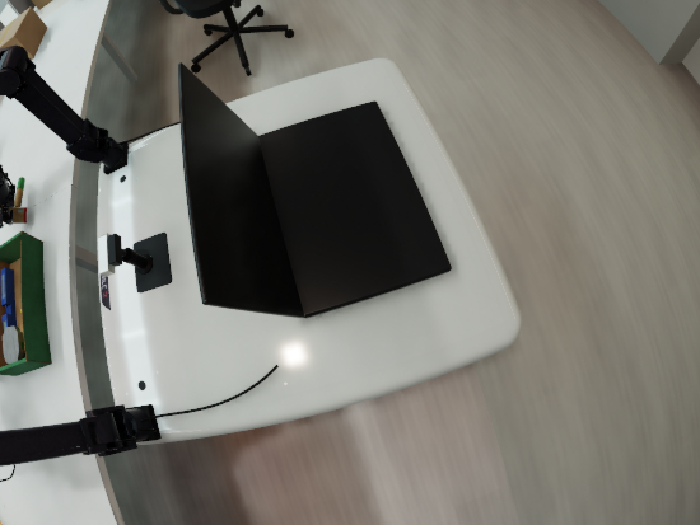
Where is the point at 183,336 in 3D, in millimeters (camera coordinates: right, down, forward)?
(-298, 138, 589)

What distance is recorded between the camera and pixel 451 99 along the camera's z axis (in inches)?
62.30

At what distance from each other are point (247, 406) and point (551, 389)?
119.4cm

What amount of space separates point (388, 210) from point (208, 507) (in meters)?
1.37

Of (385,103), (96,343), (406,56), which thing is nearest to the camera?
(385,103)

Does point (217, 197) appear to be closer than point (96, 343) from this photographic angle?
Yes

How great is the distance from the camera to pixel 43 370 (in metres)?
0.58

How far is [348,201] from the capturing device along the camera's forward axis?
2.034 feet

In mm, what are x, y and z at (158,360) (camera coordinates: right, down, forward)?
(-351, 187, 578)

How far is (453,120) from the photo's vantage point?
1547 mm

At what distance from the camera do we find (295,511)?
44.41 inches

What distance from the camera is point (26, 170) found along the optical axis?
74.3 centimetres

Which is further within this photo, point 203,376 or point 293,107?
point 293,107

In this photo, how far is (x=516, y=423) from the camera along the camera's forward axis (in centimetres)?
117.6

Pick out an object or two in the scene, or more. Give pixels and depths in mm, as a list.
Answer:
- laptop (309, 202): 623 mm

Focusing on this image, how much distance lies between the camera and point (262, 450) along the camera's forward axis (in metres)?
1.20

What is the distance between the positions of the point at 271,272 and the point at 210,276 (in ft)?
0.51

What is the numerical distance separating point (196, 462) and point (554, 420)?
1.42 m
